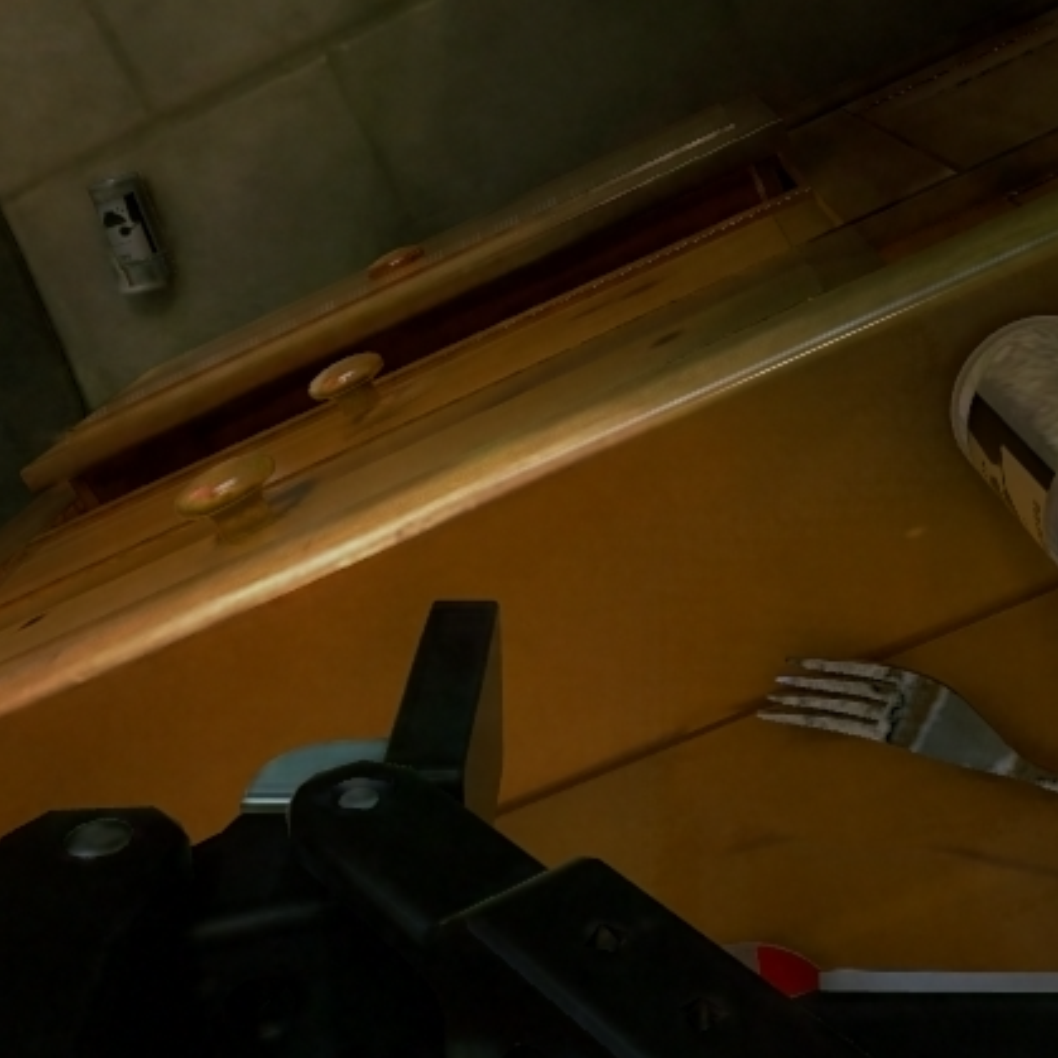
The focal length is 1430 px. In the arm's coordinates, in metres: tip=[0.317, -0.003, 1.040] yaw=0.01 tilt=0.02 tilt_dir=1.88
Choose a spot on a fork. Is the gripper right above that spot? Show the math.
Fork: pixel (950, 733)
Where the gripper would land: (677, 94)
Gap right in the picture ~ 0.057 m
Gap up in the picture ~ -0.109 m
Picture right, in the arm's axes = (cos(yaw), sin(yaw)) = (cos(0.01), sin(0.01)) = (1.000, 0.010)
Picture up, in the arm's axes = (-sin(yaw), cos(yaw)) = (-0.010, 1.000)
Move = gap right * picture right + gap up * picture up = 0.057 * (1.000, 0.010) + (-0.109) * (-0.010, 1.000) = (0.058, -0.108) m
Target = tip + move = (0.317, -0.003) + (0.058, -0.108) = (0.375, -0.111) m
Distance to move = sqrt(0.058**2 + (-0.108)**2) = 0.123 m
Lined up (within 0.02 m)? 0.123 >= 0.02, so no
